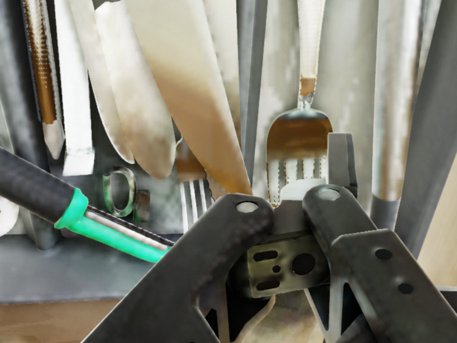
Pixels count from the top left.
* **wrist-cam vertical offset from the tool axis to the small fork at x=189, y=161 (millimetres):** 60 down
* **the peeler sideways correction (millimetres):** 165 left
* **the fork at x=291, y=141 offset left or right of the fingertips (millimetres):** 47 left
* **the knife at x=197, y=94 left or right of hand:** left
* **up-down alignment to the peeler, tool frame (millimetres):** 64 down
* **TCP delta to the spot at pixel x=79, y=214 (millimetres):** 157 left, 77 down and 91 forward
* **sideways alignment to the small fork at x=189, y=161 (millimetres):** 103 left
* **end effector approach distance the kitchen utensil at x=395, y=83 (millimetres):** 96
